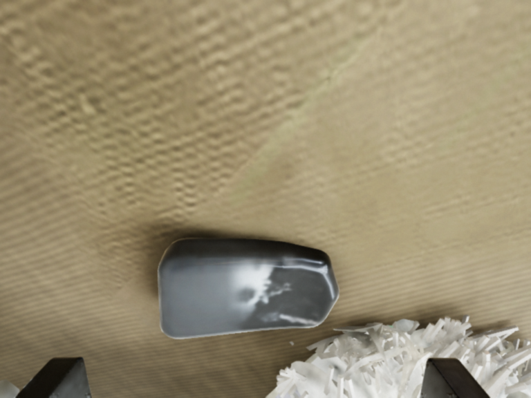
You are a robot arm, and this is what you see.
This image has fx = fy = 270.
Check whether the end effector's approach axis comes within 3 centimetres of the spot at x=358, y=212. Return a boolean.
False

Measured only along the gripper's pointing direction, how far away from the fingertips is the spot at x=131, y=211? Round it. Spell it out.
Three centimetres.

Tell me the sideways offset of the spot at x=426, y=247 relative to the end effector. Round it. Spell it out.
Right seven centimetres.

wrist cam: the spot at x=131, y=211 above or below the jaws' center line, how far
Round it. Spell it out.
Up three centimetres.

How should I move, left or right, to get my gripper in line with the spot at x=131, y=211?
Left.

